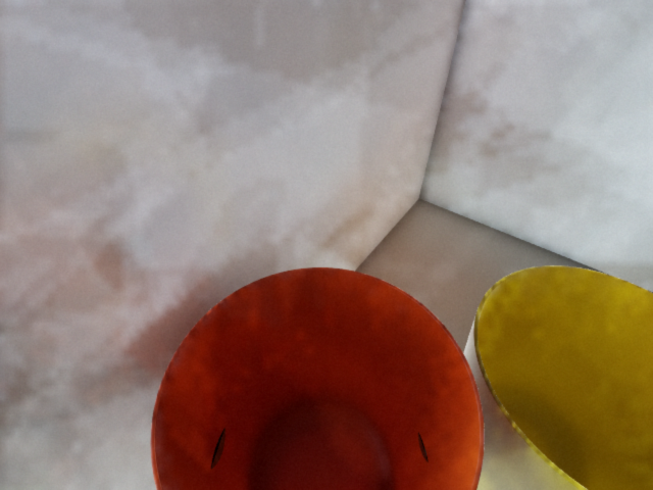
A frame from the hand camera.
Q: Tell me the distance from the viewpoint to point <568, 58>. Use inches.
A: 7.4
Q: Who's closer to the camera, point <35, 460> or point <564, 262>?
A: point <35, 460>
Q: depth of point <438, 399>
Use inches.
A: 4.2
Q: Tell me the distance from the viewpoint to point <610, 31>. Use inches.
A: 6.8
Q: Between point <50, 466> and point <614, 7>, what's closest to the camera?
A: point <50, 466>
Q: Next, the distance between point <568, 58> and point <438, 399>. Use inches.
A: 7.4
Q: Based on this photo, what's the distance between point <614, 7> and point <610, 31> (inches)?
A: 0.4
